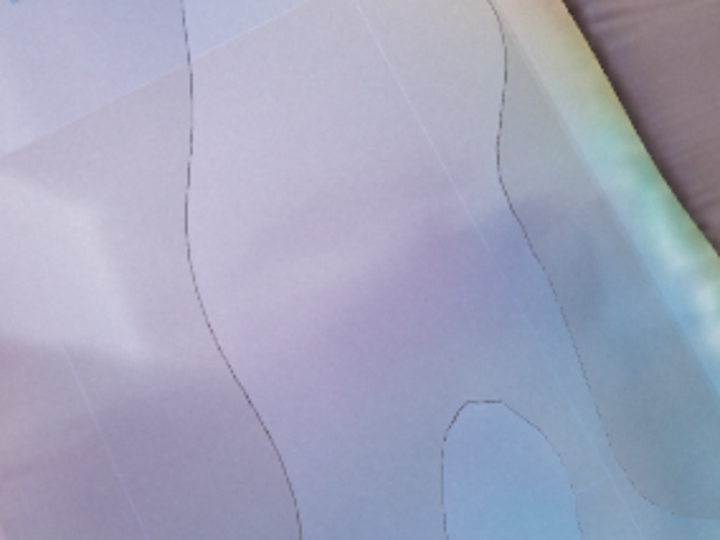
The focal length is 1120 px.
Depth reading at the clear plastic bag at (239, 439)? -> Close to 46.4 centimeters.
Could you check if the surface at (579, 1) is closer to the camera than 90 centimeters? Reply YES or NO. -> YES
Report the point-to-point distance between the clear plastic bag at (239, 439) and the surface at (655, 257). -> They're about 18.6 centimeters apart.
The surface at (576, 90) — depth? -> Depth: 46.7 centimeters.
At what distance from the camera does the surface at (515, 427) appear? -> Roughly 45.1 centimeters from the viewpoint.
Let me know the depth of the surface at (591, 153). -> Estimated at 46.3 centimeters.
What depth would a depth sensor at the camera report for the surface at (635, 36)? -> Its depth is about 47.5 centimeters.
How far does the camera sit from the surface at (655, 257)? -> 45.6 centimeters, roughly.
